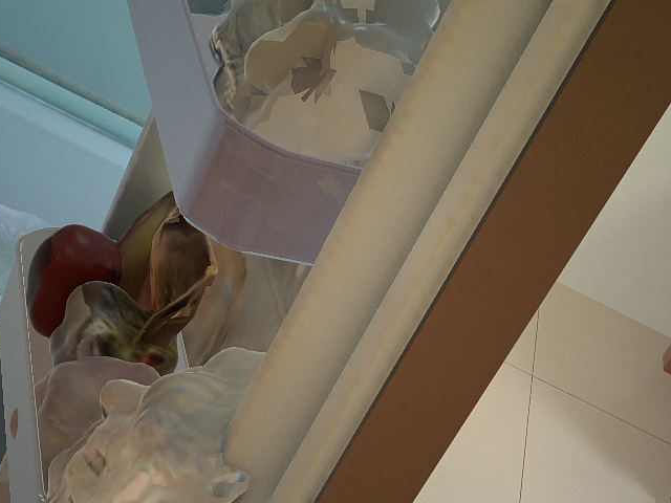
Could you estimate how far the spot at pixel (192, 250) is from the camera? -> 116.9 cm from the camera.
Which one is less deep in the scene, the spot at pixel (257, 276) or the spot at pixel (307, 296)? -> The spot at pixel (307, 296), by the look of it.
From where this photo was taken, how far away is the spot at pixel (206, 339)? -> It's roughly 118.2 cm from the lens.
